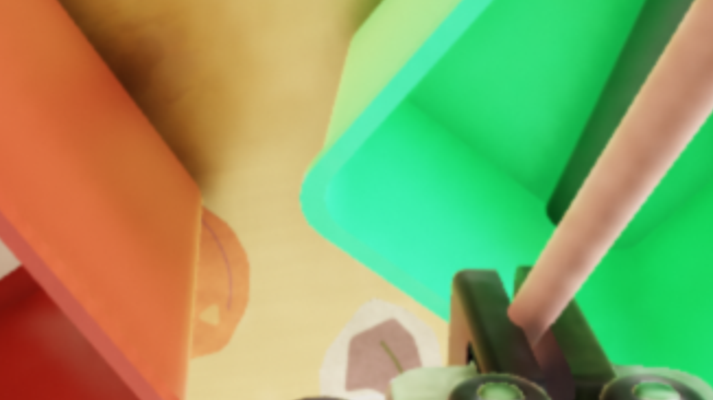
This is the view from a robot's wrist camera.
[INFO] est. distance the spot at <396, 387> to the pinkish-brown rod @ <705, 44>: 6.5 cm.
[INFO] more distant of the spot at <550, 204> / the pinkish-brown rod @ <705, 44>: The spot at <550, 204>.
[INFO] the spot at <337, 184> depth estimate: 21.8 cm.
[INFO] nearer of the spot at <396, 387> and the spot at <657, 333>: The spot at <396, 387>.
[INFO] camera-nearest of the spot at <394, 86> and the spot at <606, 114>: The spot at <394, 86>.
